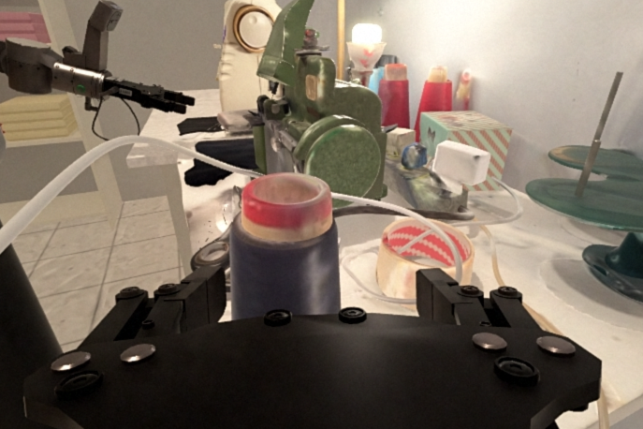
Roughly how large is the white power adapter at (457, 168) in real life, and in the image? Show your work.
Real size ~ 6.2 cm
Edges: (450, 190), (466, 145)
Size in the image = sqrt((466 - 450)**2 + (190 - 145)**2) = 48 px
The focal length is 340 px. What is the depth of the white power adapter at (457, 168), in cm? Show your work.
Depth = focal length * real size / size in the image = 340 * 6.2 / 48 = 43.9 cm
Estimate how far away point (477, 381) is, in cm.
4.9
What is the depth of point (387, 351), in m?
0.058
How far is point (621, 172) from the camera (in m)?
0.357
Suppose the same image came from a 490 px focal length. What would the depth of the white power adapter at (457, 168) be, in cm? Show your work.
Depth = focal length * real size / size in the image = 490 * 6.2 / 48 = 63.3 cm
